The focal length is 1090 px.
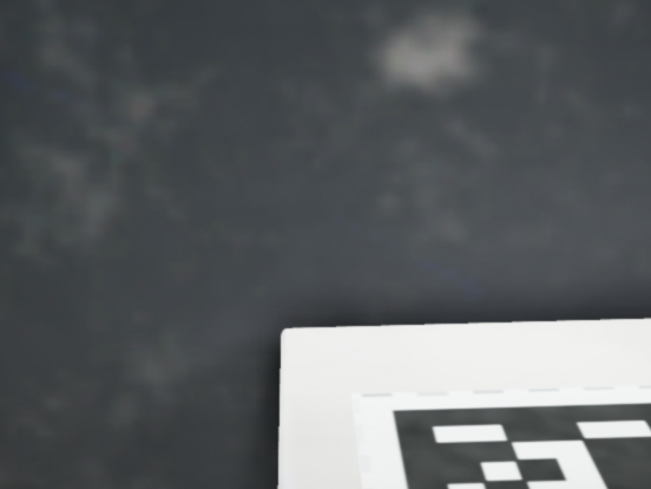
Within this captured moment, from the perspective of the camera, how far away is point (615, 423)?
7.7 cm

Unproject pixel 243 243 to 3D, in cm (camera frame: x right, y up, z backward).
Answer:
(-0.7, 0.0, -9.9)

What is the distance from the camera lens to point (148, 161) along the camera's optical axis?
96mm

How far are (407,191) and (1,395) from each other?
0.042 meters

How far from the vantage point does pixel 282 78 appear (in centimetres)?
9.5

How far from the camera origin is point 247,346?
0.334 ft

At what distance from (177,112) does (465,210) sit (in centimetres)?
2.7

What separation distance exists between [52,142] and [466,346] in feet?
0.131

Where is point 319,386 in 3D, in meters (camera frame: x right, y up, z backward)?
(-0.001, -0.011, -0.084)

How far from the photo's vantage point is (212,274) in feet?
0.327

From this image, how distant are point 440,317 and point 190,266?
0.93 inches

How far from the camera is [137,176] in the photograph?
0.318 feet

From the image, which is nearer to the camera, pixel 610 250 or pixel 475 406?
pixel 475 406

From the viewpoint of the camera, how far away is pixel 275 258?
0.326 feet

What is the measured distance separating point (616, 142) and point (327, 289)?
2.9cm

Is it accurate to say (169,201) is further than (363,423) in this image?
Yes

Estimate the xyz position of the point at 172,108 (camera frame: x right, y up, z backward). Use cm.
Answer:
(-1.3, 1.2, -9.5)

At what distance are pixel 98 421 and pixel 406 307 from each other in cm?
3.1

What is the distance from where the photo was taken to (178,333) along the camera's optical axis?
10.1cm

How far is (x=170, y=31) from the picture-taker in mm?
93

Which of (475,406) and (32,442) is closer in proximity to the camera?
(475,406)
